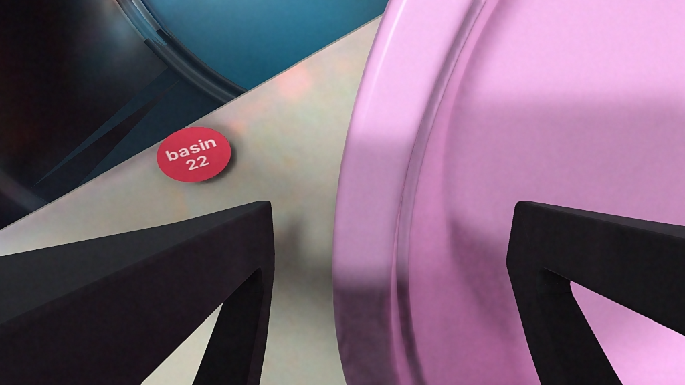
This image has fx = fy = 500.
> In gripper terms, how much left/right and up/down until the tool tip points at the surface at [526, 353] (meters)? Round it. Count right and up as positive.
(0.06, -0.08)
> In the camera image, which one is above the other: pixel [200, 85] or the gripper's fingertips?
pixel [200, 85]
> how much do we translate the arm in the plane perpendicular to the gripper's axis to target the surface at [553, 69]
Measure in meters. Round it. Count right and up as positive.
(0.05, 0.02)
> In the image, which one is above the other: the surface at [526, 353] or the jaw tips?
the jaw tips
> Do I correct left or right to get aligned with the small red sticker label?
left
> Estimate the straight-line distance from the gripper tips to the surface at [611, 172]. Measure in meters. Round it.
0.10
